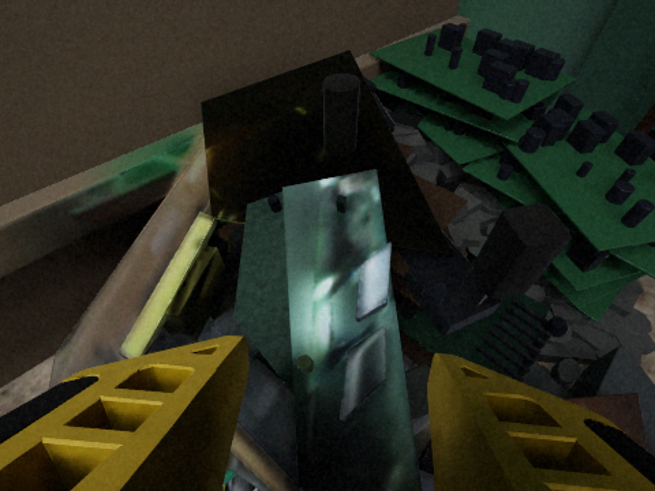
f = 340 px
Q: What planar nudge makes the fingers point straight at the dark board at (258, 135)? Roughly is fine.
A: Left 0.06 m, up 0.03 m.
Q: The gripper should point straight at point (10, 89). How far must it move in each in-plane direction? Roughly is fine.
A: Left 0.18 m, up 0.06 m.
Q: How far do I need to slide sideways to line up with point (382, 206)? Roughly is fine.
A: Right 0.02 m.
